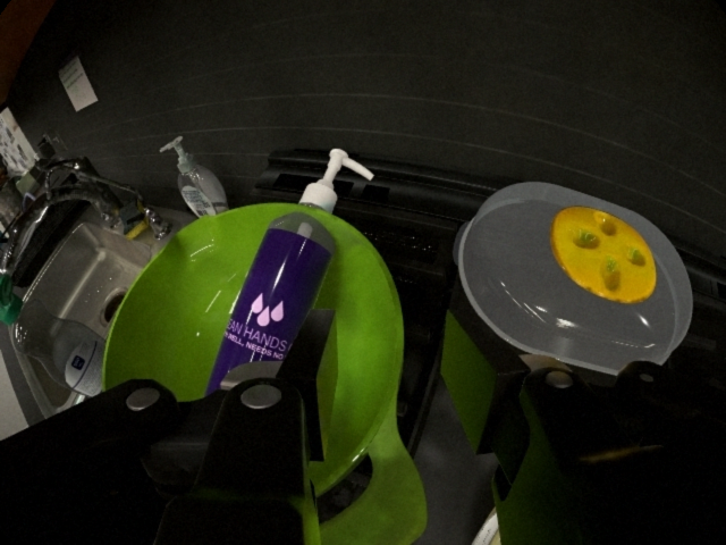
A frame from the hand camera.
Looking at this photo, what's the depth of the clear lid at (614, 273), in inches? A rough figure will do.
I'd say 7 inches.
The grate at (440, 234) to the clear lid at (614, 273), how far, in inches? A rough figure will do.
approx 6 inches
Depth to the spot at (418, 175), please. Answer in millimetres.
Maybe 313 millimetres.
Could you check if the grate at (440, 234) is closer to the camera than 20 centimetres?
nope
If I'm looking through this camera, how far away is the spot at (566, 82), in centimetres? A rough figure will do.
20 centimetres from the camera.
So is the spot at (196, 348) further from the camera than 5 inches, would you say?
yep
